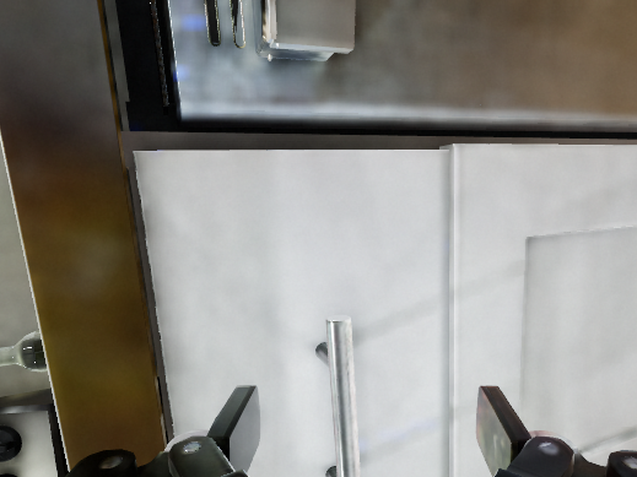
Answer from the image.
How far must the end effector move forward until its tips are level with point 334,139?
That'd be 102 mm.
Looking at the image, how far left or right of the fingertips is point 431,54?
Maybe 36 mm right.
Compute the distance from the fingertips to point 63,68.
Estimated at 169 mm.
Gripper needs to face point 334,139. What's the shift across and up/down?
Shift 16 mm left and 104 mm up.
what's the forward distance to point 431,54 from the fingertips along the approach axis
Estimated 104 mm.
up or down, end-effector frame, gripper line to point 431,54, how far
Go 146 mm up.
